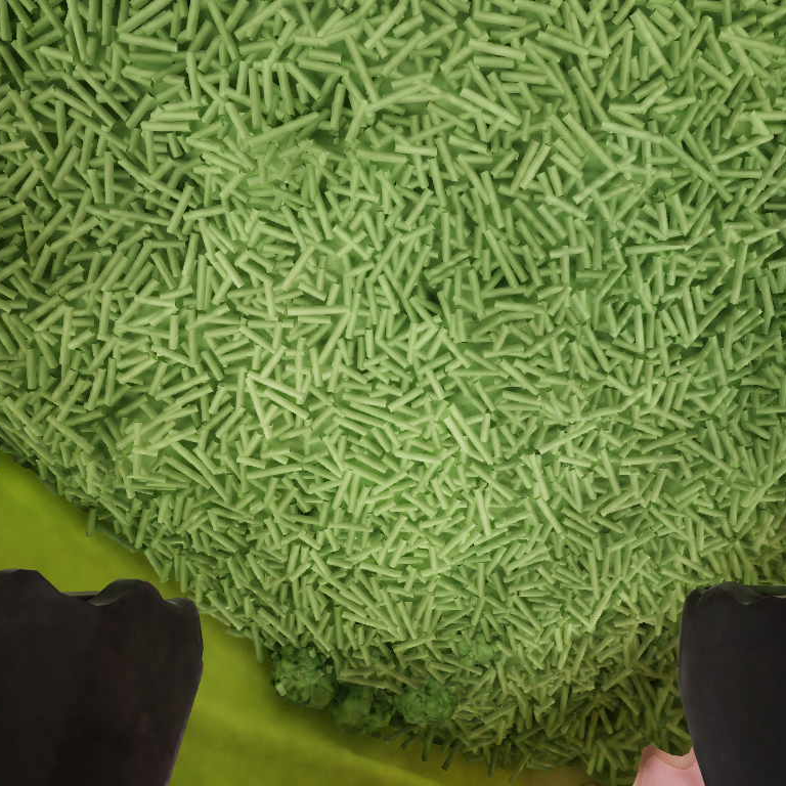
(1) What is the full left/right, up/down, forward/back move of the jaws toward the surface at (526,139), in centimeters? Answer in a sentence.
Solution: It's 1.8 cm to the right, 2.7 cm up and 9.3 cm forward.
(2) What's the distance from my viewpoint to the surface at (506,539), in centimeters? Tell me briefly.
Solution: 17.7 cm from the camera.
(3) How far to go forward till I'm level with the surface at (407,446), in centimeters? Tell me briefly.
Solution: Around 8.1 cm forward.
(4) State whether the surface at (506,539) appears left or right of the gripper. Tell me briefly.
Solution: Right for the surface at (506,539).
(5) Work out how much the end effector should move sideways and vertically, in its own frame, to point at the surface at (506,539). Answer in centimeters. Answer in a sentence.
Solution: The alignment correction needed for the surface at (506,539) in gripper coordinates is 1.6 cm to the right and 6.2 cm down.
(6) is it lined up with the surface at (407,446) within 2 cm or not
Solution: no
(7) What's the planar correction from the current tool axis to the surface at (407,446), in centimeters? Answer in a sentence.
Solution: To line the gripper up with the surface at (407,446) in its own frame, it should move 0.7 cm to the left and 3.7 cm down.
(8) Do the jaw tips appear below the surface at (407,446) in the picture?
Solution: Yes.
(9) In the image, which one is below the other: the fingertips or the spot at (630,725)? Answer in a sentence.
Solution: The spot at (630,725) appears below the fingertips in the image.
